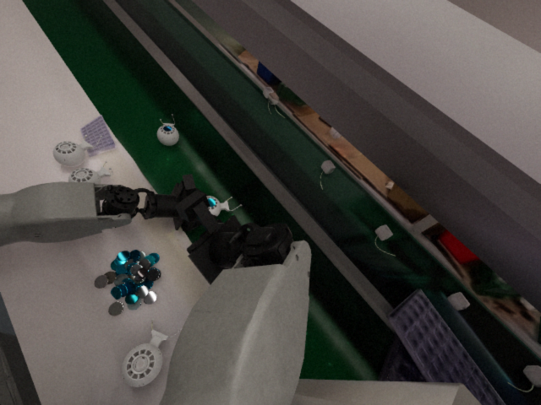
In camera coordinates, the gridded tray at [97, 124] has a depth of 743 millimeters.
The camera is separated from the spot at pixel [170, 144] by 781 millimeters.
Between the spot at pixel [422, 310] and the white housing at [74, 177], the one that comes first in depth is the white housing at [74, 177].
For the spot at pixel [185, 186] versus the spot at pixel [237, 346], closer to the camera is the spot at pixel [237, 346].
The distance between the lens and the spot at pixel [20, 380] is 769 millimeters.
